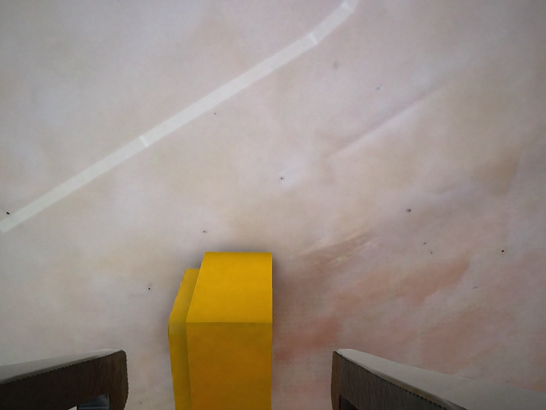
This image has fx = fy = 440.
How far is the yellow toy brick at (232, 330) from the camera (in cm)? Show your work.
Physical span ~ 2.4 cm
Edge pixels: (167, 330), (271, 330)
Apparent span = 271 - 167 = 104 px
Distance = focal length * physical span / apparent span = 440 * 2.4 / 104 = 10.2 cm
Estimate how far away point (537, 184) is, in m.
0.120
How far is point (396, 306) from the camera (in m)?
0.135
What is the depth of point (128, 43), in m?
0.106
